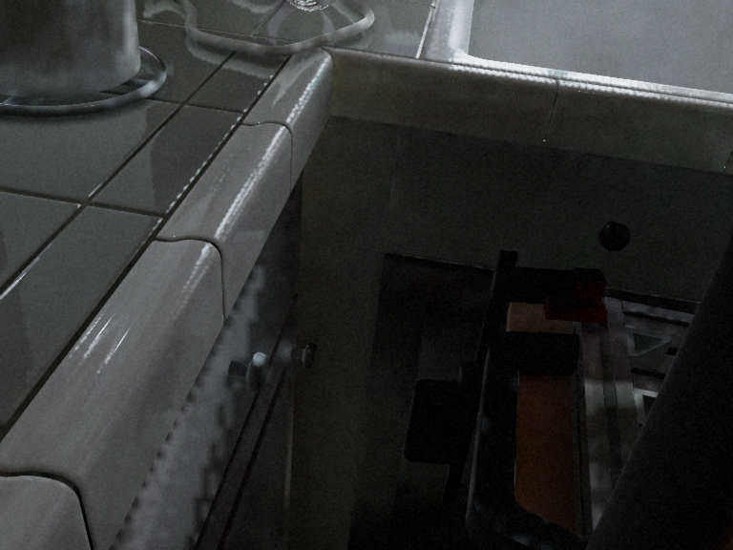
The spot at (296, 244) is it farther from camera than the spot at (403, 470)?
No
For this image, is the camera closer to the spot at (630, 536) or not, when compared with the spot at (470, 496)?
Yes
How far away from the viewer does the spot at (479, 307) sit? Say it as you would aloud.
Seven hundred fifty-one millimetres
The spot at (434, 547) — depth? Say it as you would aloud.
Nine hundred ninety-five millimetres
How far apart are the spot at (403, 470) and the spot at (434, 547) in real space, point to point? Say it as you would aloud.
One hundred sixty-four millimetres
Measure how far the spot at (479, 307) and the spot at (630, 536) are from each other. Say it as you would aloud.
Five hundred forty-three millimetres
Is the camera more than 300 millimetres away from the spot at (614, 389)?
Yes
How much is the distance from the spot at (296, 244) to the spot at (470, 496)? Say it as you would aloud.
Three hundred seventeen millimetres
